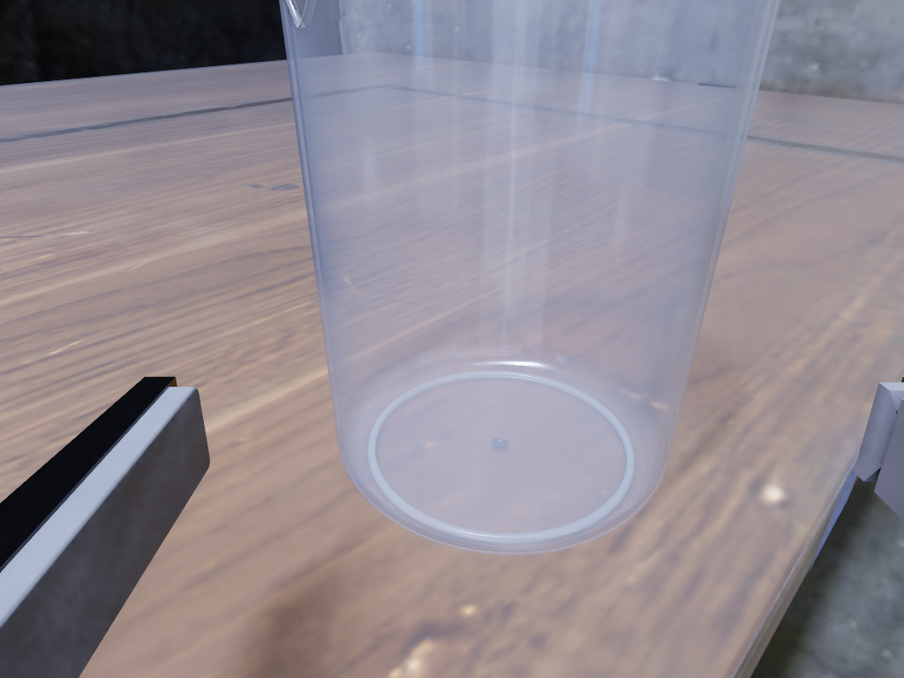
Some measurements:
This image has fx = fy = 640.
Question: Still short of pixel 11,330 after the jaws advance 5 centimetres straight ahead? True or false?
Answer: true

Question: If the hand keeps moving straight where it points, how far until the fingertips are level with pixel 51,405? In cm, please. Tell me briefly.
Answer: Close to 7 centimetres.

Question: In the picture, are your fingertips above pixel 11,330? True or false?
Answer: False.

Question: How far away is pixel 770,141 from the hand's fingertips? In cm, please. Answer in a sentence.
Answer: I estimate 40 centimetres.

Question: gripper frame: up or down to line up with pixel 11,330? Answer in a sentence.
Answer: Shift down.

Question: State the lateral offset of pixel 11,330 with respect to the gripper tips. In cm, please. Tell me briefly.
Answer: Around 14 centimetres left.

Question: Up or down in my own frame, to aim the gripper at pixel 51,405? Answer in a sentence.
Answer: You'd move down.

